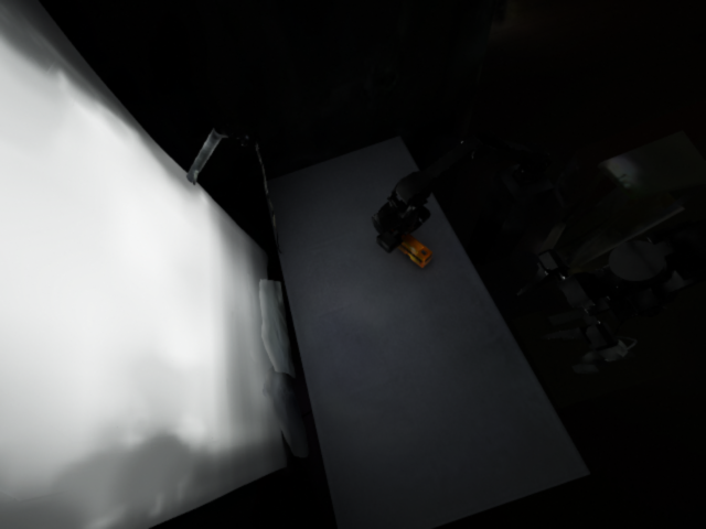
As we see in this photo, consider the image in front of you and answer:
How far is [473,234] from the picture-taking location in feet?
4.83

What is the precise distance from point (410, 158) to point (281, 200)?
0.53 meters

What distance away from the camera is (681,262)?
1.404ft

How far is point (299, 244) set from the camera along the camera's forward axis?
1089 mm

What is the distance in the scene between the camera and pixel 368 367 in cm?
86.8

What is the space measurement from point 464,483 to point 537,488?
160 mm

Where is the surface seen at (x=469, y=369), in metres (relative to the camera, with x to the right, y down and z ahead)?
(0.316, 0.286, 0.827)

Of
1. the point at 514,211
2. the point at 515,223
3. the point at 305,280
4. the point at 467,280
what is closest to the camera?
the point at 467,280

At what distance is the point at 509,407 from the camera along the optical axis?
30.53 inches

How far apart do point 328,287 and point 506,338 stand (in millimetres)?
548

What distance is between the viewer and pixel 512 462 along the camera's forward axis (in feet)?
2.38

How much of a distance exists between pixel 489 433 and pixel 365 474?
12.74 inches

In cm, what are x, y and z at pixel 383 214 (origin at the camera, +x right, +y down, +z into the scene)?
(7.8, -13.0, 78.6)

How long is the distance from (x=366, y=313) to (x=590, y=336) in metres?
0.56

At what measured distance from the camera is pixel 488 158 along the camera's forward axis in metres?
0.77

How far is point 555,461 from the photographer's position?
714 mm

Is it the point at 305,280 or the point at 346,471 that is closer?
the point at 346,471

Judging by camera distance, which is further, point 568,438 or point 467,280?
point 467,280

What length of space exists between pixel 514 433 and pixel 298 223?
91.2 cm

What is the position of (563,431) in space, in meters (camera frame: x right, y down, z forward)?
(0.509, 0.405, 0.737)

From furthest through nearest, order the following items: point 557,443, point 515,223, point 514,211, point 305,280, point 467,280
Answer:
point 515,223, point 514,211, point 305,280, point 467,280, point 557,443

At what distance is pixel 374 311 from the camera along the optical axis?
3.079ft

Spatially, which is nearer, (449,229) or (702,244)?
(702,244)
